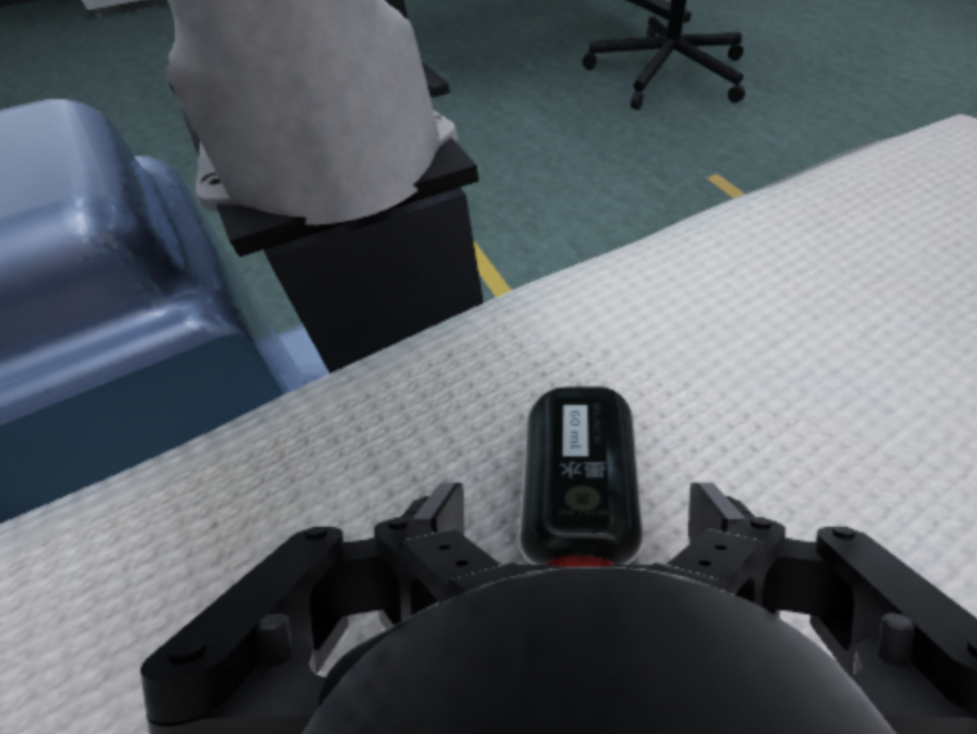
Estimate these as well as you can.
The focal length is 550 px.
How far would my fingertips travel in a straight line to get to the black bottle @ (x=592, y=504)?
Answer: 1.1 inches
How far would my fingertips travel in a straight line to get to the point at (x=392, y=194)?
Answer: 11.1 inches
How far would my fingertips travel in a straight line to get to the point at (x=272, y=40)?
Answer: 11.6 inches
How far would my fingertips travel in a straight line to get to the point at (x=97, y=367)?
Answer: 14.3 inches
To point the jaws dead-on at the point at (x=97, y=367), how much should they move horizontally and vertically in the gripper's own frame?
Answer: left by 12.3 inches, up by 1.2 inches
